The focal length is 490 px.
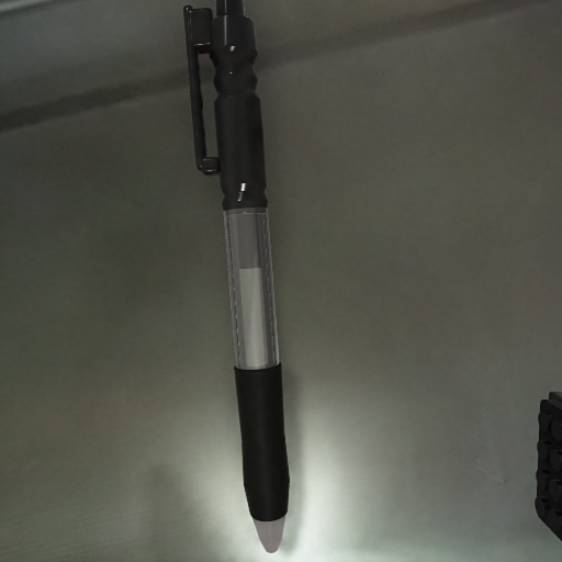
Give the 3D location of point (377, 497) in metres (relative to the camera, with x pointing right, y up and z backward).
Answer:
(0.026, -0.058, -0.131)

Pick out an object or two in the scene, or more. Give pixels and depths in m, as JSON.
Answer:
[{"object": "pen", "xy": [243, 191], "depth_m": 0.114}]

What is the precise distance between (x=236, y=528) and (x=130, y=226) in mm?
85

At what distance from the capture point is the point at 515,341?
12.9 centimetres

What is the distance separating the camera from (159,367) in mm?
128

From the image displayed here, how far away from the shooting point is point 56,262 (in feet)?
0.414

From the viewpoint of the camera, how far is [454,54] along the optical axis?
124mm

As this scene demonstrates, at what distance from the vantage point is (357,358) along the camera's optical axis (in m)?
0.129

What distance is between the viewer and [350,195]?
0.126m

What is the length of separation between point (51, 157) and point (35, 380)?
58mm

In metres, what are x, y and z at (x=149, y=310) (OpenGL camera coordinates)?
(-0.034, -0.008, -0.127)

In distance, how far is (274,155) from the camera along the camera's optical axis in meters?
0.125

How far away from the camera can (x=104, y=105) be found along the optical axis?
124 millimetres
